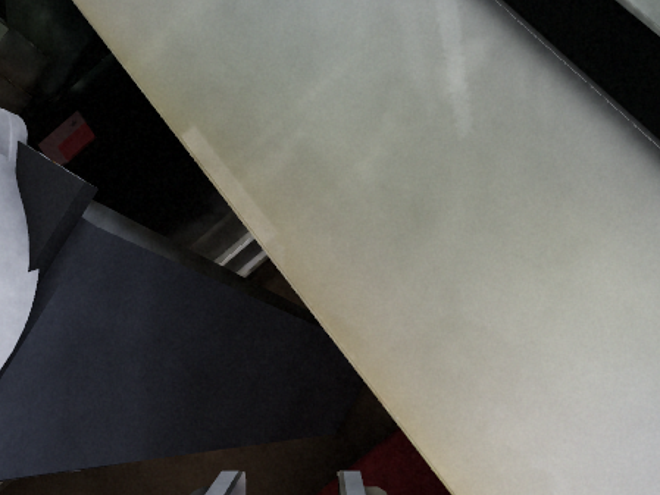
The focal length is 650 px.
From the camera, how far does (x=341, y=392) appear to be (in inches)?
34.93

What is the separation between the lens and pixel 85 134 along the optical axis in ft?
2.363

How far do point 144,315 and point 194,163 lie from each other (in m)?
0.521

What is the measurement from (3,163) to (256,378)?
1.071ft

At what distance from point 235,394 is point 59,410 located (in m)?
0.220

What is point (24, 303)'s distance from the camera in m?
0.289

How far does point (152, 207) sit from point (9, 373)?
0.599m

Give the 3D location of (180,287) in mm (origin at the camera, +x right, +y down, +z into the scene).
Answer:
(-90, 24, 390)

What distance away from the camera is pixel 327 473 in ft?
3.196

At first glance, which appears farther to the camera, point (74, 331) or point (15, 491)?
point (15, 491)

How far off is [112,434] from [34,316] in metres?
0.137

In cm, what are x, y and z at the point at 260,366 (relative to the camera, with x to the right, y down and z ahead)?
(-6.1, 10.6, 57.1)

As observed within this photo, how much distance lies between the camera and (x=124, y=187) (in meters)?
0.807

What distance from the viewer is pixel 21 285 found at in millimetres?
288

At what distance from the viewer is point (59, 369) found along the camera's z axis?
0.328 m

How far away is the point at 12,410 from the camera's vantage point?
312mm

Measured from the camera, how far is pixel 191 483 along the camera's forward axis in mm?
1024

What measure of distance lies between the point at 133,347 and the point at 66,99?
1.543 ft

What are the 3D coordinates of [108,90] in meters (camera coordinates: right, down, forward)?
(-0.249, -0.176, 0.735)
